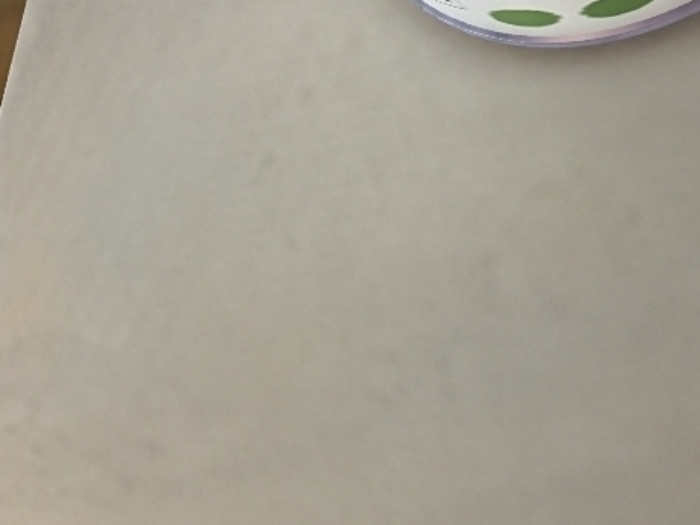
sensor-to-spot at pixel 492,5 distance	8.6 centimeters
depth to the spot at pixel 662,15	9.3 centimeters
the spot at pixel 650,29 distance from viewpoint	9.6 centimeters
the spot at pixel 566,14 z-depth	8.8 centimeters
